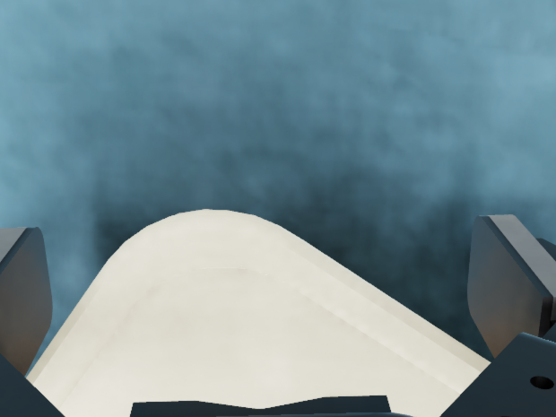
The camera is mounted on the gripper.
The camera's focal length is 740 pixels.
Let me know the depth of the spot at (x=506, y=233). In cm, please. 13.4 cm
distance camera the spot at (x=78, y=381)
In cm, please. 13.0 cm
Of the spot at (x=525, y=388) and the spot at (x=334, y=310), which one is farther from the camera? the spot at (x=334, y=310)
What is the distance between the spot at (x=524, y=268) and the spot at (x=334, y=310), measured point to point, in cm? 3.2 cm
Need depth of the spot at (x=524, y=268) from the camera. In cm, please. 12.0 cm
